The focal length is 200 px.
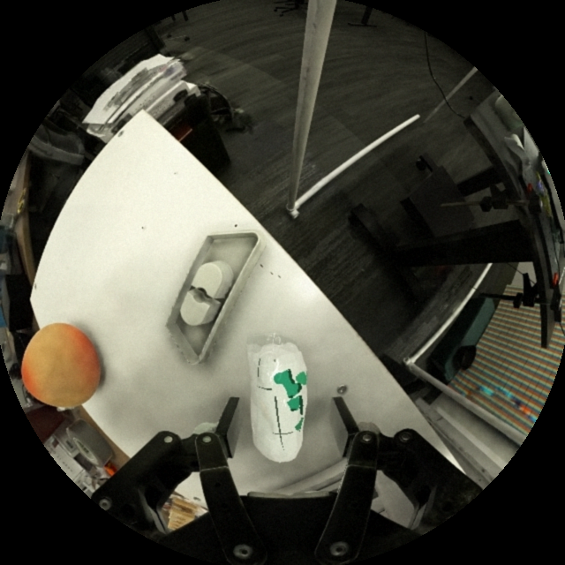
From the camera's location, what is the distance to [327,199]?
0.951m

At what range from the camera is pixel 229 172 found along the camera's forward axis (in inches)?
36.92

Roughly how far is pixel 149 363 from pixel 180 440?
0.254 ft

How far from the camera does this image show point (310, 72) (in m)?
0.181

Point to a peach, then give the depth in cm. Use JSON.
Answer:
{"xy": [79, 372], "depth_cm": 8.2}

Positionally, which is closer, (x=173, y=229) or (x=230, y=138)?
(x=173, y=229)

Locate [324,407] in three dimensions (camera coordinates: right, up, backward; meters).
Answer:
(0.030, -0.090, -0.122)

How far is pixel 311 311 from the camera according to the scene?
119 millimetres

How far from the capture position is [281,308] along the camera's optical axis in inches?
4.66

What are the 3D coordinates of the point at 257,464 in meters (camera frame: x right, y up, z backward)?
(-0.022, -0.161, -0.123)

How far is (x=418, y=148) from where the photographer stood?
94.2 centimetres

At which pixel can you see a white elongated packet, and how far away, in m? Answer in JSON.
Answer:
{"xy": [272, 405], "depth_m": 0.097}

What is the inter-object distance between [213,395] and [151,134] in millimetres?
216

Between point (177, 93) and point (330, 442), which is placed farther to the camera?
point (177, 93)

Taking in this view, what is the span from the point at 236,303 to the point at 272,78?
1.707 meters

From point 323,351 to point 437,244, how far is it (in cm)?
64.9

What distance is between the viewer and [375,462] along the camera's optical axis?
0.167ft

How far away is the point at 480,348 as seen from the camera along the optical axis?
0.734m

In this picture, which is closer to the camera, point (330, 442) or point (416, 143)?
point (330, 442)
